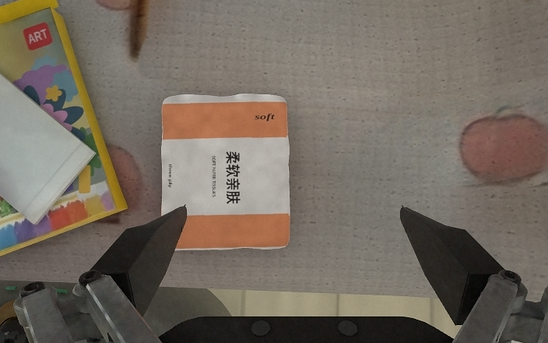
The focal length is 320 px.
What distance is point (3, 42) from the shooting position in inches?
10.03

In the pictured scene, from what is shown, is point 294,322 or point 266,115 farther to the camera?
point 266,115

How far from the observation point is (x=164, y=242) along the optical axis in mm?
127

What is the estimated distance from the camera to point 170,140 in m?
0.22

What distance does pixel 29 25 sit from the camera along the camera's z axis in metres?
0.26

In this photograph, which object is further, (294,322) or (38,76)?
(38,76)

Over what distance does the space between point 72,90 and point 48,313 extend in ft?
0.75

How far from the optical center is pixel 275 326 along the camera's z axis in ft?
0.24

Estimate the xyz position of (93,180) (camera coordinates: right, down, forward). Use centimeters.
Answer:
(-13.6, 0.7, 24.3)

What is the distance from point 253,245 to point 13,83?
0.737ft

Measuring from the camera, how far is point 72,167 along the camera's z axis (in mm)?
242

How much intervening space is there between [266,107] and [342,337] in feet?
0.56

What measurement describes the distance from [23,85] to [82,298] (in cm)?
24.0

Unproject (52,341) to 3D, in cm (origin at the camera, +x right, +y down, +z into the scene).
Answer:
(-4.3, 3.3, 6.4)

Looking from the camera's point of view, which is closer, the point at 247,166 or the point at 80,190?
the point at 247,166

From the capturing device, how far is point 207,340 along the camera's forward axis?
71mm

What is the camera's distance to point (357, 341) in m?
0.07
